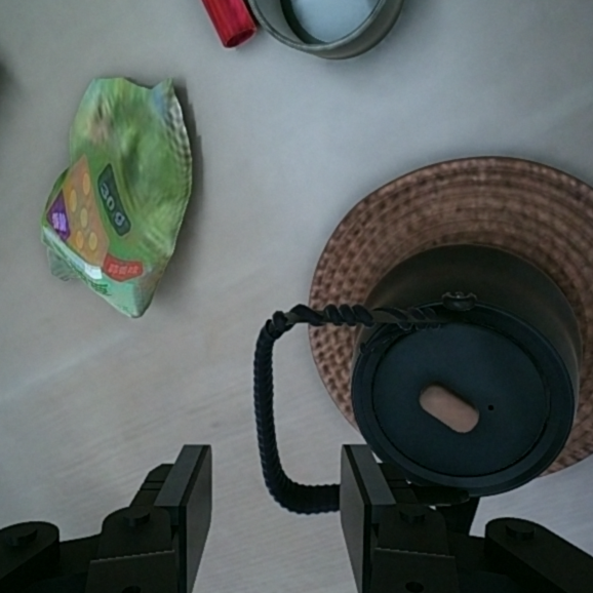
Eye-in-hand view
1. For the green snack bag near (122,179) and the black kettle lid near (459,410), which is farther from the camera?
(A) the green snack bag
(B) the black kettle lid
A
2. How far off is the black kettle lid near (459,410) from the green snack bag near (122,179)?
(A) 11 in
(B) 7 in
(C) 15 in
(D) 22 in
B
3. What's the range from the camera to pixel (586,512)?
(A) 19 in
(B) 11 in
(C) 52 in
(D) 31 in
B
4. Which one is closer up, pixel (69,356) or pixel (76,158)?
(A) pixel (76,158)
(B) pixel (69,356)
A
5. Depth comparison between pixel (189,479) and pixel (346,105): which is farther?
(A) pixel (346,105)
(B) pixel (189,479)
A
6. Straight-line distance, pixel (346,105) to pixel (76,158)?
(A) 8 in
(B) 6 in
B
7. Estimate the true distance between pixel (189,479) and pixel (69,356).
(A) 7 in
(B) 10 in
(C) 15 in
B
